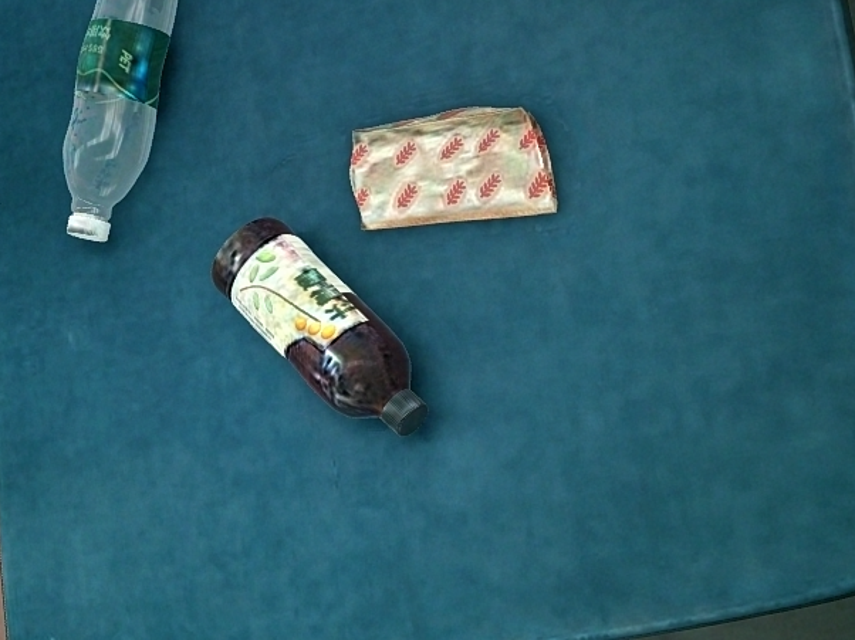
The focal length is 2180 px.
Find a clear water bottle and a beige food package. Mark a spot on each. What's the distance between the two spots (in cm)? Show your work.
Clear water bottle: at (101, 158), depth ≈ 161.4 cm
Beige food package: at (503, 149), depth ≈ 150.5 cm
Offset in the image plane ≈ 29.1 cm
Depth offset = 161.4 − 150.5 = 10.9 cm
Straight-line distance = √(offset in the image plane² + depth offset²) = √(29.1² + 10.9²) = 31.1 cm
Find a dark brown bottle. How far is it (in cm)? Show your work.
Position in the image: (318, 318)
Edge pixels: (280, 353), (347, 286)
Apparent span = √((347 − 280)² + (353 − 286)²) = 95 px
Actual span ≈ 6.5 cm
Distance from the camera = focal length × actual span / apparent span = 2180 × 6.5 / 95 = 149.2 cm
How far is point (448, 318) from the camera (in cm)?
152.2
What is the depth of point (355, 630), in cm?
151.4
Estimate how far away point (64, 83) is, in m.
1.71
